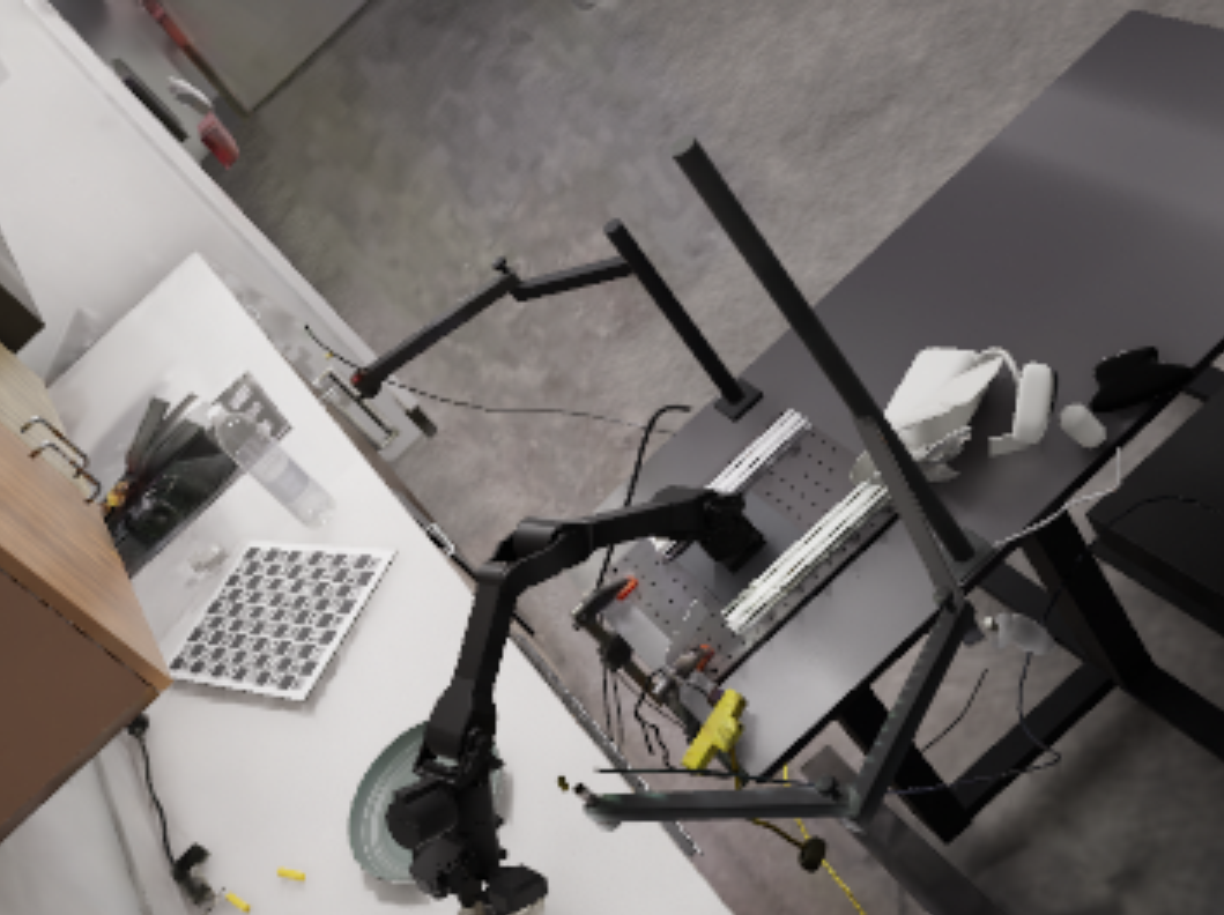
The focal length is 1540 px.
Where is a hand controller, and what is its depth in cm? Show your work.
Location: (1038, 407)
Endpoints: (1030, 443), (1041, 364)
Span in the image = √((1041 − 1030)² + (443 − 364)²) = 80 px
Physical span ≈ 9.5 cm
Depth = focal length × physical span / span in the image = 1540 × 9.5 / 80 = 182.9 cm
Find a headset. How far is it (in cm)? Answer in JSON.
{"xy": [951, 386], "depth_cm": 193.6}
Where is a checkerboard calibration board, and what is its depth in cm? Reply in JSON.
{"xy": [306, 615], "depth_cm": 251.8}
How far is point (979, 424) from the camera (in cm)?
198.4
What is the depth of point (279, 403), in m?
3.040
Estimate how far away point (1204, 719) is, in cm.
234.9
